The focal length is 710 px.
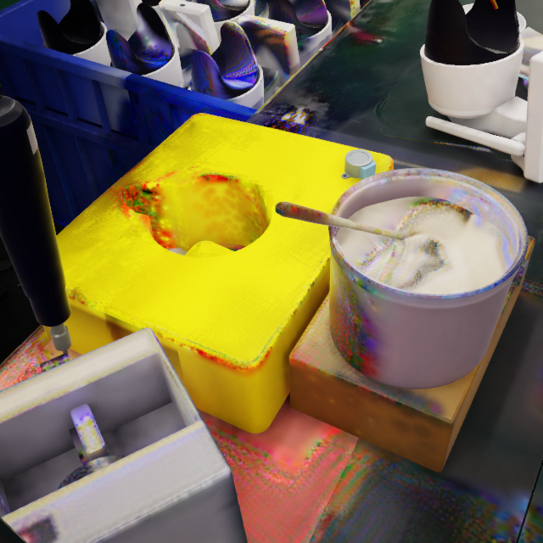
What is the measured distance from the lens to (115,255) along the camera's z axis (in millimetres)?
600

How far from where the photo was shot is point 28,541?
35.3cm

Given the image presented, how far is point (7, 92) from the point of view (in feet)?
4.202

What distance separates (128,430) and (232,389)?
0.320 feet

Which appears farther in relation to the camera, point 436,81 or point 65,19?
point 65,19

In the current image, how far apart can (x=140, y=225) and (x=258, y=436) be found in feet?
0.695

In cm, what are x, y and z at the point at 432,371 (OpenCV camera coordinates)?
(10.9, 6.8, 48.4)

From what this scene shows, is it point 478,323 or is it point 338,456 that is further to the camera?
point 338,456

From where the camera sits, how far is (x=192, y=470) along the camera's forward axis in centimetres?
37.4

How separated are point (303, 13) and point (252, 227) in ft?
2.103

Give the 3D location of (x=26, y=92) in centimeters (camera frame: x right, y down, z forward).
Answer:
(-43.8, -32.0, 127.3)

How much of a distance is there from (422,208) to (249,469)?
23.6 cm

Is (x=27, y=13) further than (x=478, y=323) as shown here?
Yes

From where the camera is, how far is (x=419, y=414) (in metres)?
0.491

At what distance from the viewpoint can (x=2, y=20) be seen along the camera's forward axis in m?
1.271

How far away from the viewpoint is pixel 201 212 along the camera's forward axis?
0.698 metres

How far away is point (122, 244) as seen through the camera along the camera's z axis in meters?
0.610
